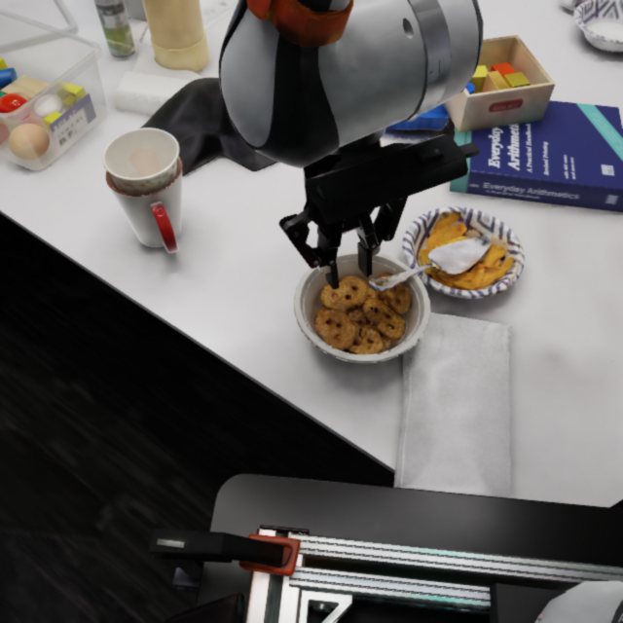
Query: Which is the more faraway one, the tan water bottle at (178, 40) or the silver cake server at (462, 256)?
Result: The tan water bottle.
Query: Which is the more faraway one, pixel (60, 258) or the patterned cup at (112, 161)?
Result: Pixel (60, 258).
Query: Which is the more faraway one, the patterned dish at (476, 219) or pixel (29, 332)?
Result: Pixel (29, 332).
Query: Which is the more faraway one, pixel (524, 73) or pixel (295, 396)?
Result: Pixel (524, 73).
